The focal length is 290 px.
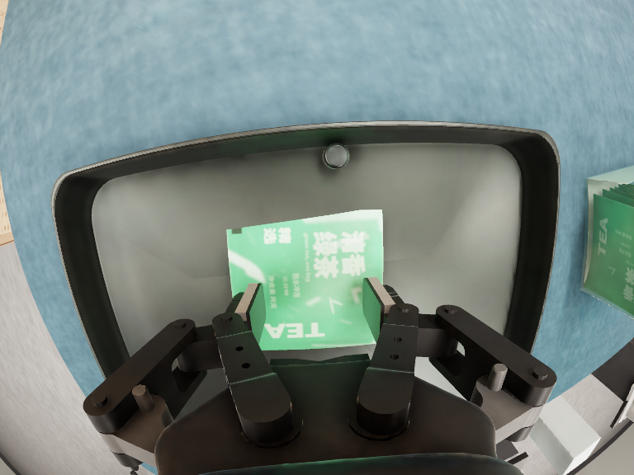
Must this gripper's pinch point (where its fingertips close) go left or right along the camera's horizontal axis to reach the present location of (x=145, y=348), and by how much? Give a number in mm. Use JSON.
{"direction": "left", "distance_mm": 58}

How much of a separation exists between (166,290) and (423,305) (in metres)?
0.168

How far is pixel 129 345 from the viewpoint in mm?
169

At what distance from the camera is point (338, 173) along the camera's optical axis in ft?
0.496

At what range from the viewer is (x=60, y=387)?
3.406 ft

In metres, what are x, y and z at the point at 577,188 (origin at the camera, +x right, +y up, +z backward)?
(0.215, 0.041, -0.167)

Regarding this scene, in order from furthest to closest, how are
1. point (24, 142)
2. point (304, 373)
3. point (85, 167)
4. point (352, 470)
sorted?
point (24, 142) → point (85, 167) → point (304, 373) → point (352, 470)

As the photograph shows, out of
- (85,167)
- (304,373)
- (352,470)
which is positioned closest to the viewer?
(352,470)

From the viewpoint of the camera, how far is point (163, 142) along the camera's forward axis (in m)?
0.149

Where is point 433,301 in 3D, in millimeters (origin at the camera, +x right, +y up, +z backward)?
(78, -43, -178)

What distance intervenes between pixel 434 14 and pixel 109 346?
0.310m

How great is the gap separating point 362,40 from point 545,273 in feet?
0.599

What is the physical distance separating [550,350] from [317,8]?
1.135 feet

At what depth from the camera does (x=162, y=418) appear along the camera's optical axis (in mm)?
62

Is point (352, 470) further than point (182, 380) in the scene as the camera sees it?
No

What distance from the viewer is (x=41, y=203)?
150 millimetres

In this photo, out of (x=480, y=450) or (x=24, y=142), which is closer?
(x=480, y=450)

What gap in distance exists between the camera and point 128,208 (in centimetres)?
14.9

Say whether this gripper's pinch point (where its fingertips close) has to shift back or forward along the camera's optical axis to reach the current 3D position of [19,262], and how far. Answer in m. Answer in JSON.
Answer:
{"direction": "forward", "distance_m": 0.714}

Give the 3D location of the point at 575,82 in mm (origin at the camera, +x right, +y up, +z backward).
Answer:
(217, 131, -146)

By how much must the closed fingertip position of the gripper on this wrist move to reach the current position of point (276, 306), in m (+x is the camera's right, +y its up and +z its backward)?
(-0.022, -0.007, -0.014)

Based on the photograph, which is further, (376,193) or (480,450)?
(376,193)

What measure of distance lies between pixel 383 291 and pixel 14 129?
30.8cm

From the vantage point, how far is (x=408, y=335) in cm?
8.3

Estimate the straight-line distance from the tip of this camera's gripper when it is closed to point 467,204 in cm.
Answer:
10.9

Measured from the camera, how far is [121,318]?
0.538 feet

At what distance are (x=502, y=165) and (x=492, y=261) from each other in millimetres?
64
